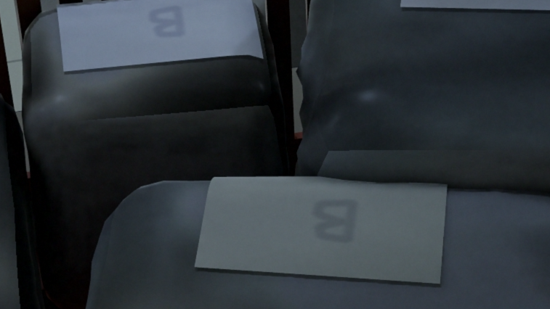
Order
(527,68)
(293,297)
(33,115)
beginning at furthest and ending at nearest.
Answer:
(33,115) > (527,68) > (293,297)

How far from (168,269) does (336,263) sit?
0.03 meters

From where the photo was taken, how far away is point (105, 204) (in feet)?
1.92

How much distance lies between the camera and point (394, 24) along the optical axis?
0.54m

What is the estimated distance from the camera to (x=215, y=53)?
1.904 ft

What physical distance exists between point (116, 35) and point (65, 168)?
0.04m

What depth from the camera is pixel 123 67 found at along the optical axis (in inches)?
22.77

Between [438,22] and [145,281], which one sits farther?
[438,22]

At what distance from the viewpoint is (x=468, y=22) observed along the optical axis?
21.29 inches

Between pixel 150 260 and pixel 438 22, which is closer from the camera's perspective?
pixel 150 260

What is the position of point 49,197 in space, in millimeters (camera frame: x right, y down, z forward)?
(-52, 10, 582)

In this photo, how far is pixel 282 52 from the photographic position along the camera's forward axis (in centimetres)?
62.9

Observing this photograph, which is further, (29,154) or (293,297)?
(29,154)

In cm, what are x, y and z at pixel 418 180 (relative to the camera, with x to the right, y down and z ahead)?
(2.9, 0.5, 51.8)

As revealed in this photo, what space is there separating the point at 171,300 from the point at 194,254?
14 mm

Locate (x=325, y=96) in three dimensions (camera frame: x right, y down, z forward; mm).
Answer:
(11, -12, 528)

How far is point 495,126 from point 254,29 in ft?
0.30

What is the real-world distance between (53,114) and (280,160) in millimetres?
54

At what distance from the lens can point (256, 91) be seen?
22.58 inches

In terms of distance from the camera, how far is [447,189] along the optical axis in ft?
1.70

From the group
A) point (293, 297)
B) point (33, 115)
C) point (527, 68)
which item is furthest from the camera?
point (33, 115)

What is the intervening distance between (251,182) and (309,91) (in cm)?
3.8

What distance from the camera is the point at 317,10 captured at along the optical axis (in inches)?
22.14
